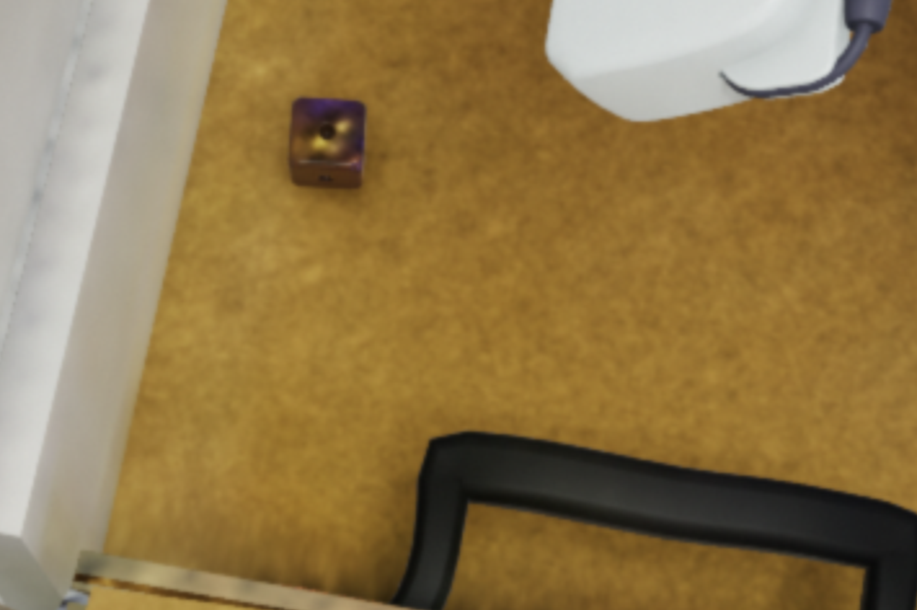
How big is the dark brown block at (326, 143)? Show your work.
Actual span ≈ 4.6 cm
Opposite edges: (324, 188), (330, 98)
Span in pixels = √((330 - 324)² + (188 - 98)²) = 90 px
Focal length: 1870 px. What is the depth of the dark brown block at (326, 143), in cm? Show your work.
Distance from the camera = focal length · actual span / span in pixels = 1870 · 4.6 / 90 = 95.6 cm
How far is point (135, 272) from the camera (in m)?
0.825
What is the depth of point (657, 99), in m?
0.488
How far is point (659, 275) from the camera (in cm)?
95.9
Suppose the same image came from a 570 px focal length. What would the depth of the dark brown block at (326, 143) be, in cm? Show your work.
Distance from the camera = focal length · actual span / span in pixels = 570 · 4.6 / 90 = 29.1 cm
